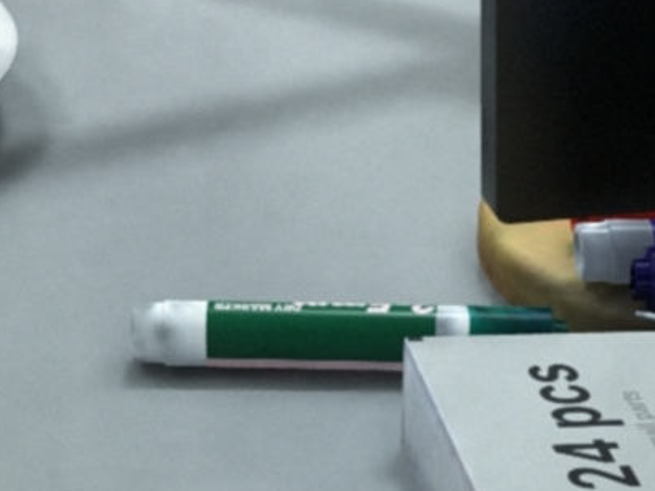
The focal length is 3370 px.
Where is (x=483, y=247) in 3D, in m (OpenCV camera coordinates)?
(0.047, 0.001, 1.006)

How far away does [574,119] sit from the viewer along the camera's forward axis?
64.8 centimetres

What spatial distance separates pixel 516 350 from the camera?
0.89 m

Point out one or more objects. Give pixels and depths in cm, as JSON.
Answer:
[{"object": "green marker", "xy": [325, 327], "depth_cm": 94.0}]

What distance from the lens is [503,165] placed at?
648 mm

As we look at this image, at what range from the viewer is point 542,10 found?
639mm

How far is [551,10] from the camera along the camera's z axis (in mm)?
639

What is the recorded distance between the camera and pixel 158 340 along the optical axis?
94.1 cm

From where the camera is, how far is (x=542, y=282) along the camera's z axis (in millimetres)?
973

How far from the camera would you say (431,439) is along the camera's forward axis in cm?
87.1

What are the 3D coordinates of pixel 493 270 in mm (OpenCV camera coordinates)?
(49, 7, 998)
